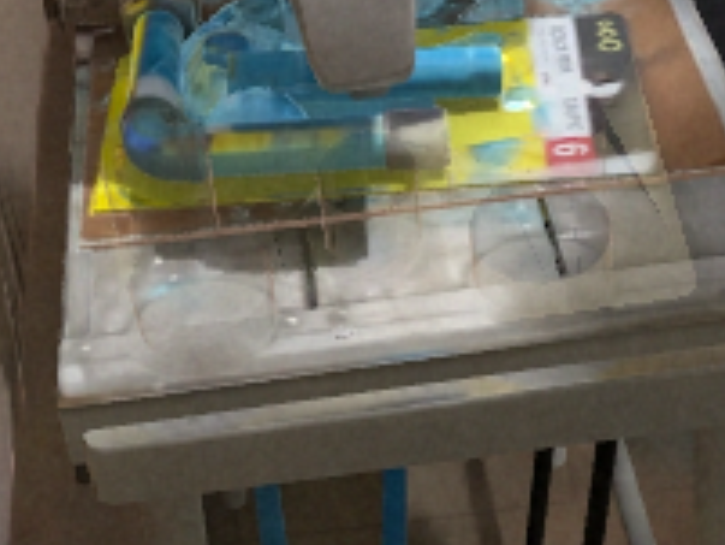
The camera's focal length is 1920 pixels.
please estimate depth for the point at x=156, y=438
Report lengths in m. 0.692 metres
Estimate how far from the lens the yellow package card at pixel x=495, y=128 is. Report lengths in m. 0.756 metres
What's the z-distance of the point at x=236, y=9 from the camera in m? 0.854 metres
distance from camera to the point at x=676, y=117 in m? 0.804 metres
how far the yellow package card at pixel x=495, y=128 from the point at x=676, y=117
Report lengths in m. 0.093 metres
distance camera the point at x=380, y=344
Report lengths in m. 0.702 metres
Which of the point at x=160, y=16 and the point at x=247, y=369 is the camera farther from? the point at x=160, y=16
